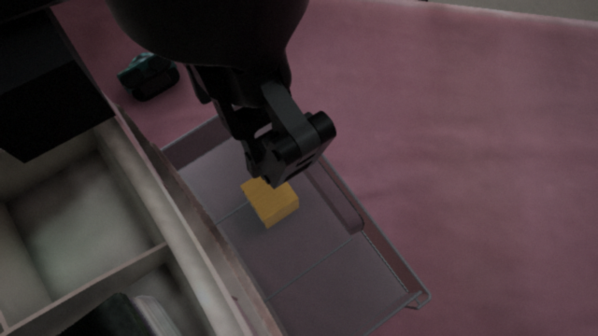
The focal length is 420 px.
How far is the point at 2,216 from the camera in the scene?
0.535 ft

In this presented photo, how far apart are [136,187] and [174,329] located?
0.172ft

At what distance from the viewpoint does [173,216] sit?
14.8cm

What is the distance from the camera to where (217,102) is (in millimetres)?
183

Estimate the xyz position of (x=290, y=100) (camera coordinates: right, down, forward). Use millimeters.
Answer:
(-3, -26, 163)

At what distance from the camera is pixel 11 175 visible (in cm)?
16.0

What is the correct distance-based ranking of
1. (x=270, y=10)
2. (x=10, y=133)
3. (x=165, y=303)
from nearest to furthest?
(x=10, y=133), (x=270, y=10), (x=165, y=303)

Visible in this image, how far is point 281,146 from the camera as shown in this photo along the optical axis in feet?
0.515

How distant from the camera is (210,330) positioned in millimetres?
144

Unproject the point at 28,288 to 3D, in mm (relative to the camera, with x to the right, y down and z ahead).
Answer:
(-96, 43, 149)

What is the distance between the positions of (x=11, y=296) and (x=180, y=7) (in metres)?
0.107

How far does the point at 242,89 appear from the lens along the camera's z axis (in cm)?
15.9

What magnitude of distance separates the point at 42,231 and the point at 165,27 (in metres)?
0.101

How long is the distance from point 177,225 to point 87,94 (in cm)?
6.1

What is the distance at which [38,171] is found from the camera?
167mm

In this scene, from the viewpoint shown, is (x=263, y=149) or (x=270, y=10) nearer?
(x=270, y=10)

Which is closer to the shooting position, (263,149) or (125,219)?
(125,219)

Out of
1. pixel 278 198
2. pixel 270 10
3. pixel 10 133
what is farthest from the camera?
pixel 278 198

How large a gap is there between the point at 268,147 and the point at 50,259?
0.312ft

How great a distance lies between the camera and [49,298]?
158mm

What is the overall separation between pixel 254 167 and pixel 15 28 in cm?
15.9

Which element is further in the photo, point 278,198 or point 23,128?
point 278,198

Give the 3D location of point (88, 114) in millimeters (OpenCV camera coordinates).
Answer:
(-53, -13, 105)
